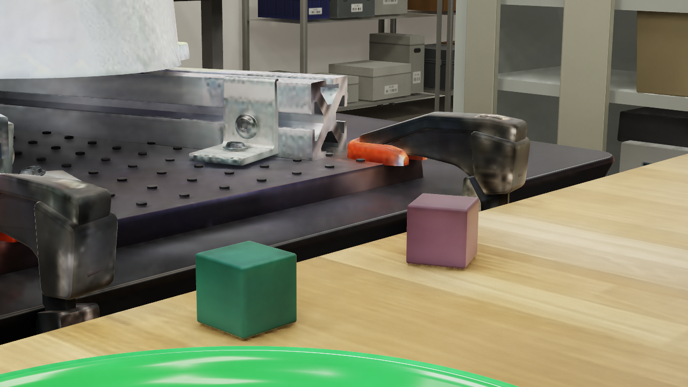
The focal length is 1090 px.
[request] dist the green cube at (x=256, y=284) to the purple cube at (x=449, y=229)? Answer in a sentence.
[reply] As the crow flies, the green cube at (x=256, y=284) to the purple cube at (x=449, y=229) is 11.1 cm.
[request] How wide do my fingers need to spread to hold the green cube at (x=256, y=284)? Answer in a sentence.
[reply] The real-world width of the green cube at (x=256, y=284) is close to 3.5 cm.
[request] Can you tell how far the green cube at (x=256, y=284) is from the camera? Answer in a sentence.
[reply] The distance from the camera to the green cube at (x=256, y=284) comes out to 36.7 cm.
